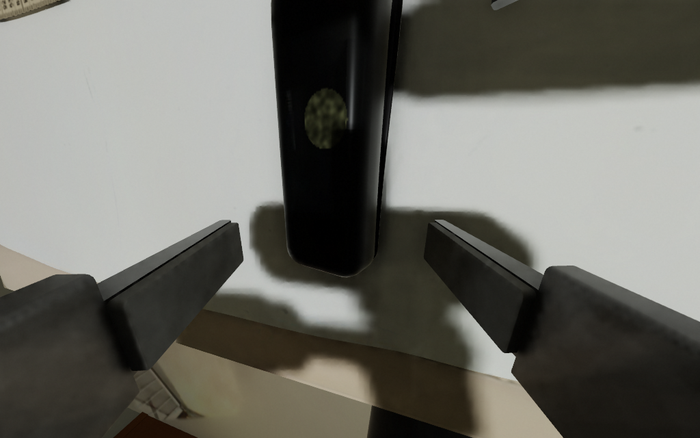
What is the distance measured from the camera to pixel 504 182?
0.370 ft

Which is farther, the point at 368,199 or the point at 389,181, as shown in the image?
the point at 389,181

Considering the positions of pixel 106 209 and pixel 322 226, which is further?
pixel 106 209

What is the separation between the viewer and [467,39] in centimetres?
10.5

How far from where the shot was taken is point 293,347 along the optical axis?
0.176 m

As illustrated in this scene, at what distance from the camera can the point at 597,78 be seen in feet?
0.313

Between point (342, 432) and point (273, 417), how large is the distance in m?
0.494

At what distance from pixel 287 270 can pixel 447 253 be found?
122 mm

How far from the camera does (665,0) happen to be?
8.6 centimetres

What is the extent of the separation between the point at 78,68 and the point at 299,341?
0.293 metres

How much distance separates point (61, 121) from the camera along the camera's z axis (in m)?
0.192

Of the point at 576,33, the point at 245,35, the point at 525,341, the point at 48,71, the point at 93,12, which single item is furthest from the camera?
the point at 48,71

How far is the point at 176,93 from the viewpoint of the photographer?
0.155 meters

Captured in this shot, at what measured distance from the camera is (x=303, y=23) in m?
0.081

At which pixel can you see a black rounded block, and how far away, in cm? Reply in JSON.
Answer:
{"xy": [329, 122], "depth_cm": 8.7}

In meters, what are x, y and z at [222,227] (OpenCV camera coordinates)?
(-0.048, 0.003, 0.078)

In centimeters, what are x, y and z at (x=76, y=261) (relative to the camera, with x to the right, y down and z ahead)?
(-29.8, 4.6, 22.6)

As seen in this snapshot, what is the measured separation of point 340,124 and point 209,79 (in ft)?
0.417
